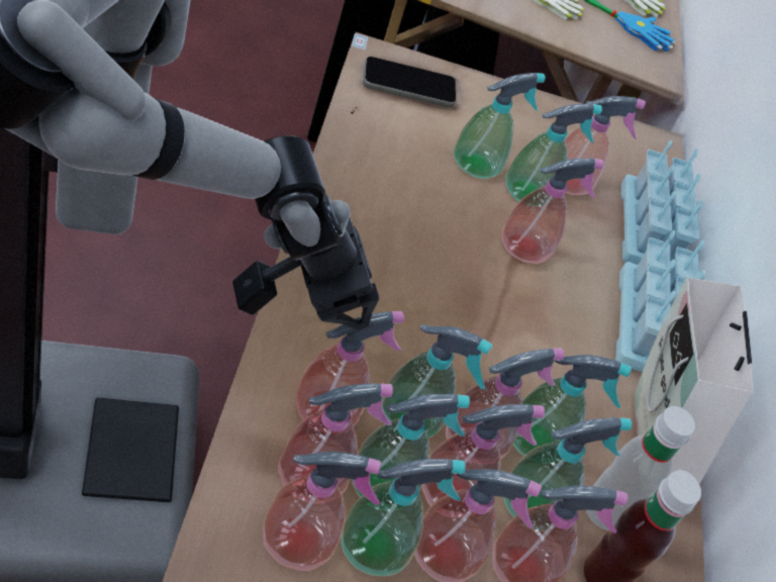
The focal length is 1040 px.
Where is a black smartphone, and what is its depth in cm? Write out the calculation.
Pixel: (376, 73)
Edges: (363, 71), (455, 93)
Span in the image = √((455 − 363)² + (93 − 71)²) = 95 px
Actual span ≈ 16.5 cm
Distance from the camera = focal length × actual span / span in the image = 1040 × 16.5 / 95 = 180.6 cm
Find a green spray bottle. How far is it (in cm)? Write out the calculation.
Pixel: (475, 152)
Edges: (470, 175), (499, 112)
Span in the image = √((499 − 470)² + (175 − 112)²) = 69 px
Actual span ≈ 11.7 cm
Distance from the camera = focal length × actual span / span in the image = 1040 × 11.7 / 69 = 176.3 cm
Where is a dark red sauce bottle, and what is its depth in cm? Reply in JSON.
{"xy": [648, 516], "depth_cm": 114.6}
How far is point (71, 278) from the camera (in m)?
2.299
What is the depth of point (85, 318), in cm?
223.8
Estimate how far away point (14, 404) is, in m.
1.626
